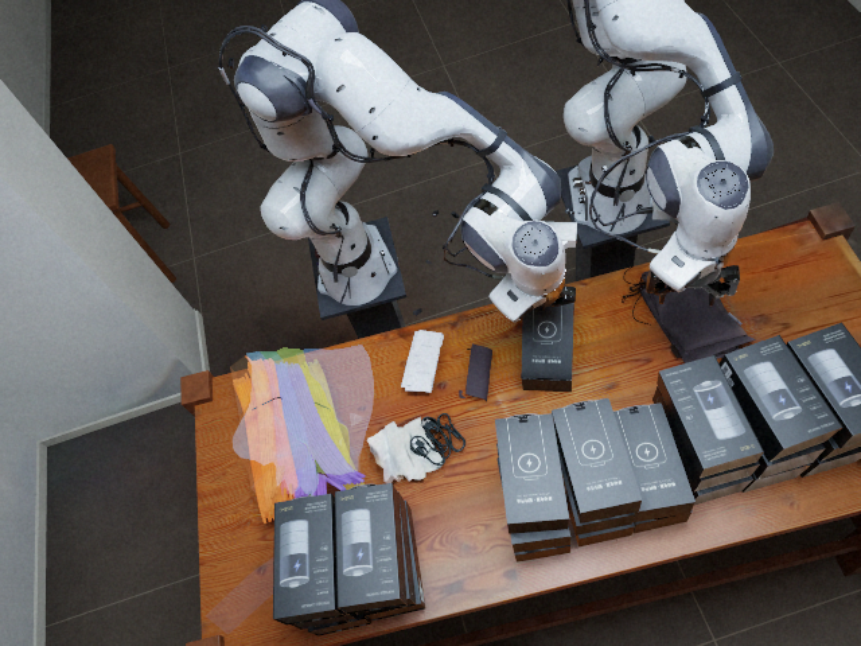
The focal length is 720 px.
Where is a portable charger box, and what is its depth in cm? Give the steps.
Pixel: (300, 537)
Endpoints: (273, 562), (336, 556)
Apparent size = √((336 − 273)² + (562 − 556)²) = 63 px
Real size ≈ 10.5 cm
Depth = focal length × real size / apparent size = 720 × 10.5 / 63 = 120.0 cm
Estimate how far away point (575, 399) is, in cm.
142.1
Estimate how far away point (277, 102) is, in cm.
100.7
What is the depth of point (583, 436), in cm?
118.8
